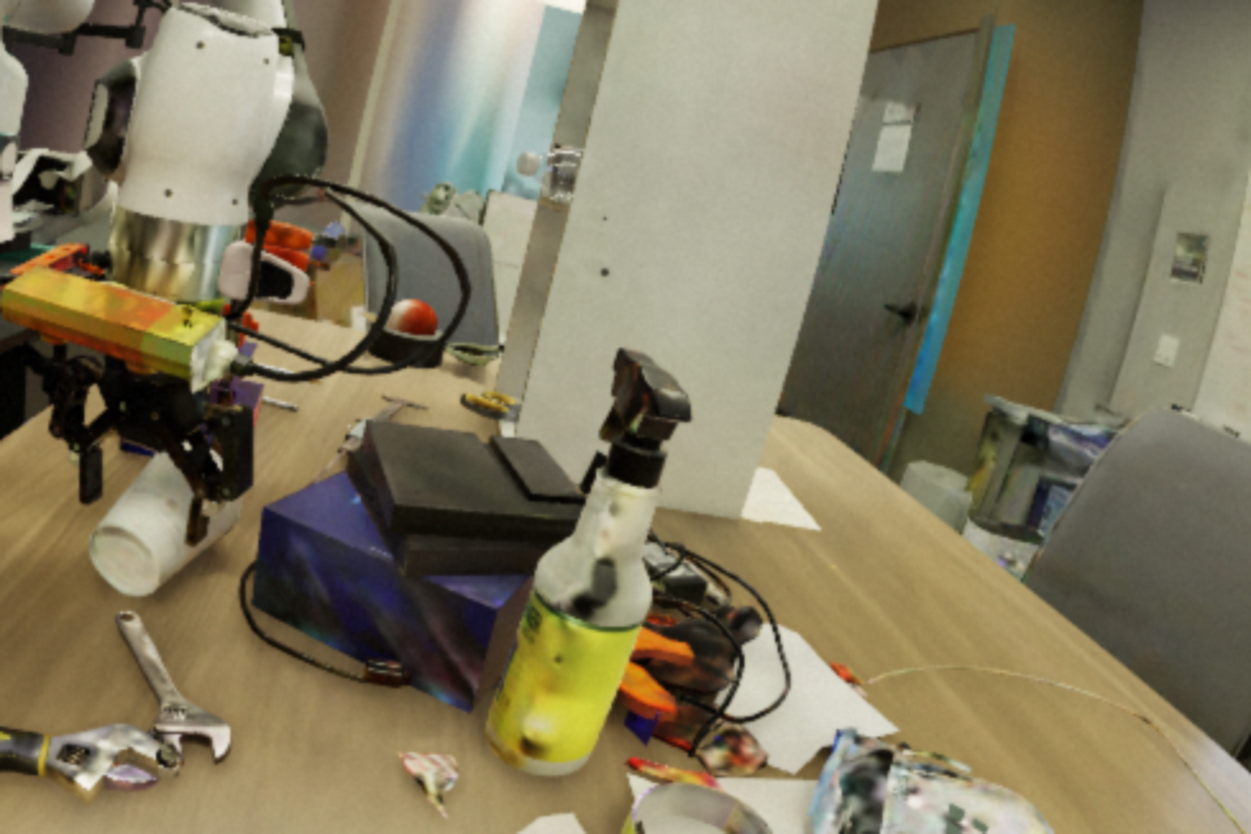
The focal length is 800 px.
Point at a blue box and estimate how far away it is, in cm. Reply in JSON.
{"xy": [344, 551], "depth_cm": 49.9}
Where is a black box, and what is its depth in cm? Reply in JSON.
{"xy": [428, 469], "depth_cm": 55.2}
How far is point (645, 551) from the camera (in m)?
0.726
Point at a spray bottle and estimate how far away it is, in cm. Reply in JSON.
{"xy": [579, 663], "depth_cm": 41.7}
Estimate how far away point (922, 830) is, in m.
0.399
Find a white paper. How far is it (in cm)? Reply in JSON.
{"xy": [812, 704], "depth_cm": 55.9}
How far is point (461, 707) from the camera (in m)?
0.484
